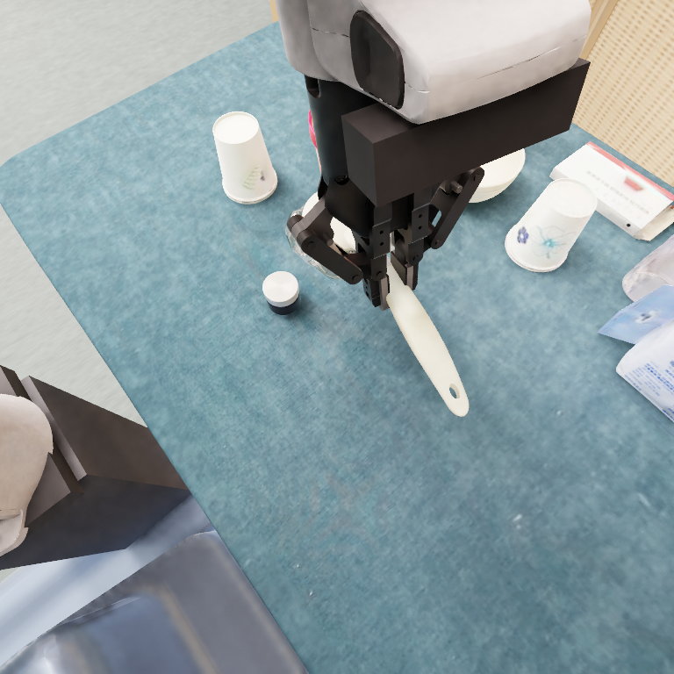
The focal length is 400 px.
Prompt: Compared to 3 cm, is the white paper cup near x=554, y=236 wider?
Response: yes

